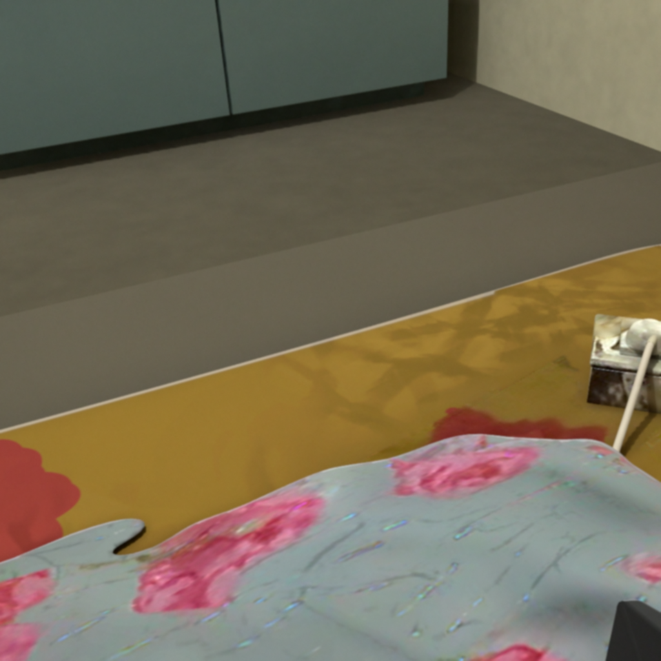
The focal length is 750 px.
> Next, the distance between the white power cord @ (639, 377) and the point at (172, 164). Measure in m. Return JSON.
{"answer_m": 0.936}
> between the white power cord @ (639, 377) and the point at (587, 468) which is further from camera
Return JSON.
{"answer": "white power cord @ (639, 377)"}
> What's the camera depth reading for the point at (22, 477) (m)? Return JSON.
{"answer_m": 0.636}
> I need to know which of the point at (529, 202) and the point at (146, 172) is farther from the camera. Return JSON.
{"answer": "point at (146, 172)"}
> Give me the range from the camera to the point at (379, 478). Measure in m. Return JSON.
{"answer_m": 0.561}
> Looking at this photo, what's the depth of the point at (172, 164) (m)? Return JSON.
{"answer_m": 1.320}
> distance camera the point at (559, 81)
Measure in m. Return JSON.
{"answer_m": 1.417}
